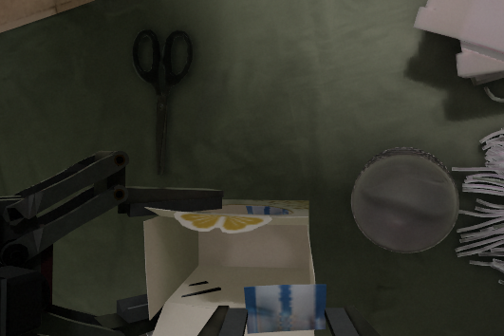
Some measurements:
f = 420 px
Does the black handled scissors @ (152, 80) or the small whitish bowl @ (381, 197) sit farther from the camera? the black handled scissors
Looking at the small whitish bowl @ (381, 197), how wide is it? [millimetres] 82 millimetres
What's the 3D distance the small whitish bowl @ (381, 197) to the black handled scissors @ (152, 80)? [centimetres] 26.7 centimetres
